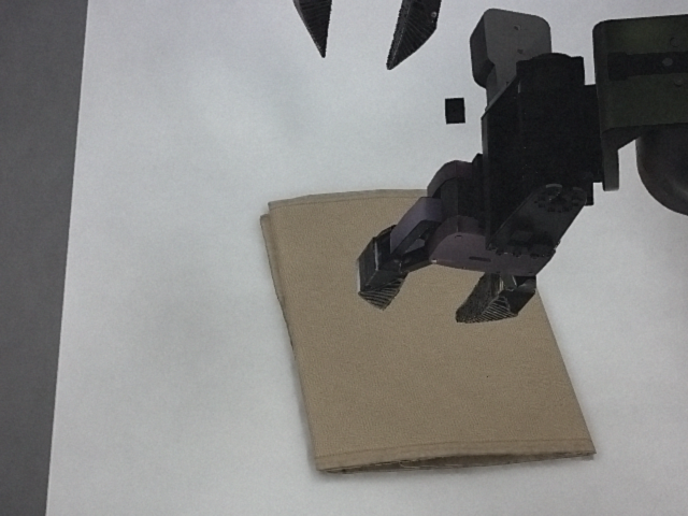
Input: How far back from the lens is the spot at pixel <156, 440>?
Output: 1.82 metres.
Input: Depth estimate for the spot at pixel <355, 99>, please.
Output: 2.19 metres.
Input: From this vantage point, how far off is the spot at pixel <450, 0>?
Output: 2.33 metres.
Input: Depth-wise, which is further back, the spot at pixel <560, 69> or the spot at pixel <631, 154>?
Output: The spot at pixel <631, 154>.
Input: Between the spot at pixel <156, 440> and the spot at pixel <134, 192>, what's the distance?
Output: 0.32 metres.
